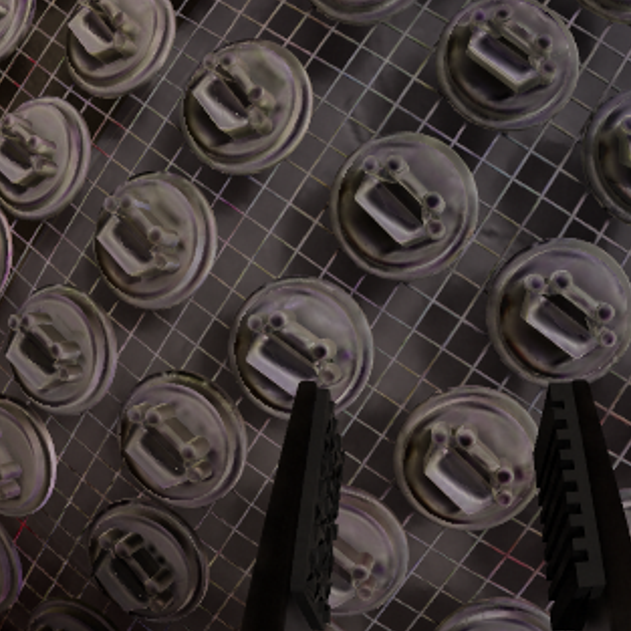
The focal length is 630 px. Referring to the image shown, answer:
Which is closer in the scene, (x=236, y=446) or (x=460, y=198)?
(x=460, y=198)

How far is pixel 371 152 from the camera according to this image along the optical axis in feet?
0.877

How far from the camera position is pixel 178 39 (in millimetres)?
353

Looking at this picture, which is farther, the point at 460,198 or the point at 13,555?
the point at 13,555

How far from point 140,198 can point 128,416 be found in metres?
0.099

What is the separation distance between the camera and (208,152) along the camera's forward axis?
28.3cm

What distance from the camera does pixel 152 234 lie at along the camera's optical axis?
0.896 feet

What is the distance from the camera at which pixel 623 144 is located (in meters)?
0.234

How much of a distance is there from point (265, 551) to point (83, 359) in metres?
0.234

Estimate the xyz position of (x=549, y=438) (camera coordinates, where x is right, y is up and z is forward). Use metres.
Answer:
(0.040, -0.022, 0.103)

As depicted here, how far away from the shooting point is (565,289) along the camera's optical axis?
0.772 feet

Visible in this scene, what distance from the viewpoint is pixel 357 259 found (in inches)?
10.95

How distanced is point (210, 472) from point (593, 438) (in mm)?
217

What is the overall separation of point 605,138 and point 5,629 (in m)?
0.497

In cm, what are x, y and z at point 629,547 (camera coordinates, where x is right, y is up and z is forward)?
(4.4, -3.6, 8.0)

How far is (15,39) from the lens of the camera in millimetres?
312
